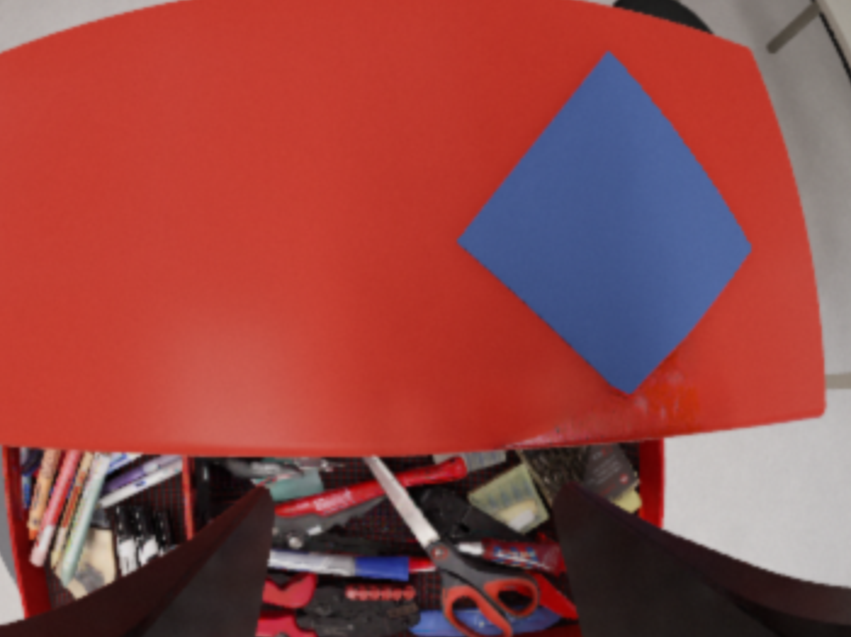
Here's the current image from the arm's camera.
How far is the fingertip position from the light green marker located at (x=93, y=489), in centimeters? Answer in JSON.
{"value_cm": 27.3}
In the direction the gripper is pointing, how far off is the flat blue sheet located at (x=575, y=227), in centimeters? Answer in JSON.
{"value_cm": 13.4}
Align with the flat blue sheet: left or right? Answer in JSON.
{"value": "right"}
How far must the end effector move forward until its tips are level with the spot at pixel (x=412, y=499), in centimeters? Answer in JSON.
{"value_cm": 11.0}
